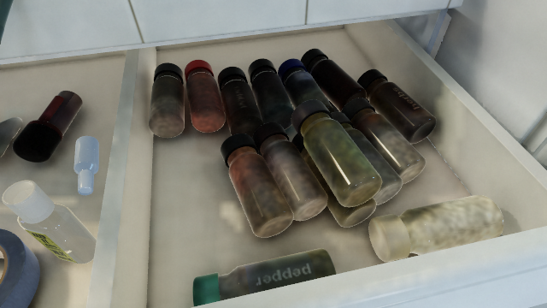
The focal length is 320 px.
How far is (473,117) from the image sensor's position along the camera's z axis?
0.327 meters

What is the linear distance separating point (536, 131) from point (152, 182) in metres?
0.392

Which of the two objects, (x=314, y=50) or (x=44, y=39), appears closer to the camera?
(x=44, y=39)

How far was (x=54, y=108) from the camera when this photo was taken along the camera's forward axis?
0.395 metres

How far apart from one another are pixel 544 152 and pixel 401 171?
12.4cm

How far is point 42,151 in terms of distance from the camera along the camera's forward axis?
36.1cm

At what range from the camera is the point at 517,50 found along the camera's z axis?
30.1 cm

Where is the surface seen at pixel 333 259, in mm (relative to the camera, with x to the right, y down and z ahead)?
(56, 99, 300)

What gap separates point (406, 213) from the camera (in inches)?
11.56

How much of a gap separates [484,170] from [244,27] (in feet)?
0.916

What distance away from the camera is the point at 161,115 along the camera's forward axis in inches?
14.82

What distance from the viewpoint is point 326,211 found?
0.335m

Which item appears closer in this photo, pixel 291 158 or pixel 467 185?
pixel 291 158

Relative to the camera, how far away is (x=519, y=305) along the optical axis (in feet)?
0.853

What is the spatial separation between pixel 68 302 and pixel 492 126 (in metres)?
0.421

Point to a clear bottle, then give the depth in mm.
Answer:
[56, 234], 254 mm

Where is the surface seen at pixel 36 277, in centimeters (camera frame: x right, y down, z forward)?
(-20.8, 10.8, 28.1)

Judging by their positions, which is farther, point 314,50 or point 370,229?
point 314,50
